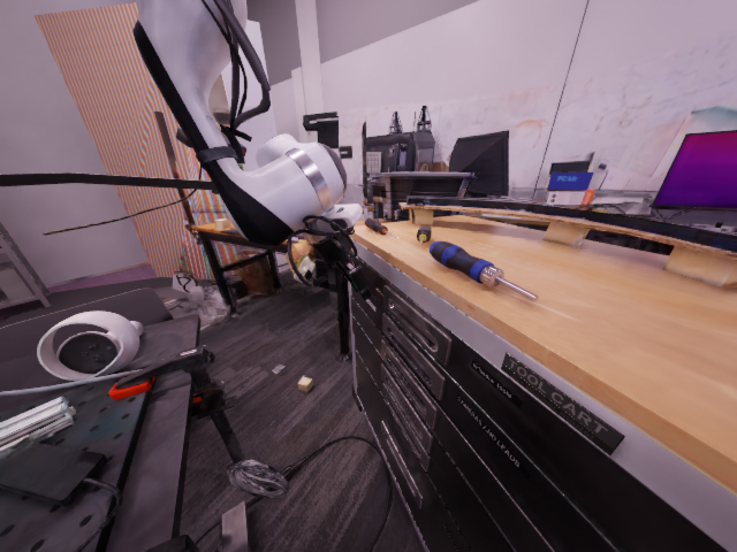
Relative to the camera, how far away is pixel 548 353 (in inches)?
7.93

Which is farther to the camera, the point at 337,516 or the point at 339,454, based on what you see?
the point at 339,454

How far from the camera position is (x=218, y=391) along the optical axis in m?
0.338

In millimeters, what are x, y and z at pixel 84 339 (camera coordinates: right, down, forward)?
(-414, 93, 325)

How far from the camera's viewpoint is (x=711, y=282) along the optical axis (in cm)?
30.6

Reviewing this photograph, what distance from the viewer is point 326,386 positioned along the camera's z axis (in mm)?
1179

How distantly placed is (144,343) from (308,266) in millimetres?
321

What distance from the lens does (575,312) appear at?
252mm

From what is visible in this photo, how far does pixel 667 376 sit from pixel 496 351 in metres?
0.117

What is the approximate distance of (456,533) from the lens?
40.7 centimetres

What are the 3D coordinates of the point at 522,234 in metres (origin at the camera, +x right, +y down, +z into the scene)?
(0.392, -0.107, 0.568)

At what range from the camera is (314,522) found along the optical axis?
0.721 metres

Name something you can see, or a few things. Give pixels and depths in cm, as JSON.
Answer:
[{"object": "blue screwdriver", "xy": [455, 260], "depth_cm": 34.0}, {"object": "black curved track", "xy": [697, 247], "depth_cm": 29.7}, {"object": "drawer", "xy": [527, 489], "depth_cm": 24.8}]

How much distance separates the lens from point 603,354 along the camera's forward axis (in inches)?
7.60

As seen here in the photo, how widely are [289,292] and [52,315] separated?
52.57 inches

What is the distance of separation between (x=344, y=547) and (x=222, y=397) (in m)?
0.723

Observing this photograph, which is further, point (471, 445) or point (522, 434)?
point (471, 445)

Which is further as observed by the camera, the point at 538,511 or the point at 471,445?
the point at 471,445
